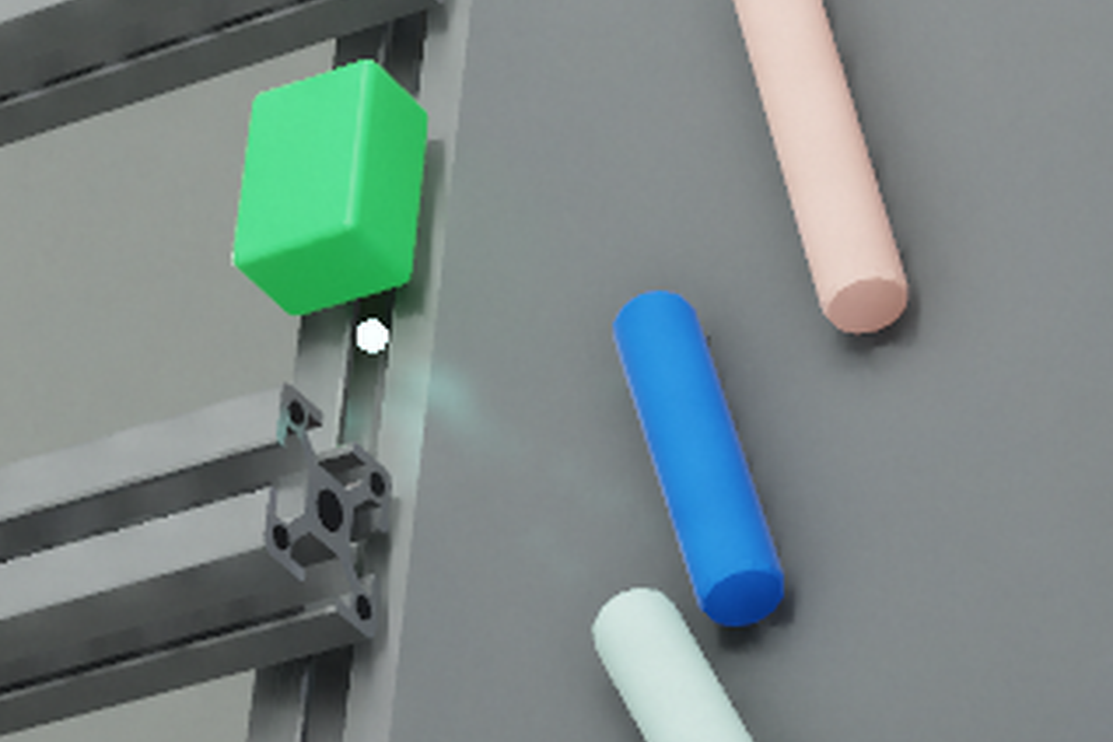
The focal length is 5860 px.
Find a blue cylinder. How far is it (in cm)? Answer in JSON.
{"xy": [663, 376], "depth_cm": 86.2}
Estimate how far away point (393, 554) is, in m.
0.90
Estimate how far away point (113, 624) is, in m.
0.89
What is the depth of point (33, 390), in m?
2.15
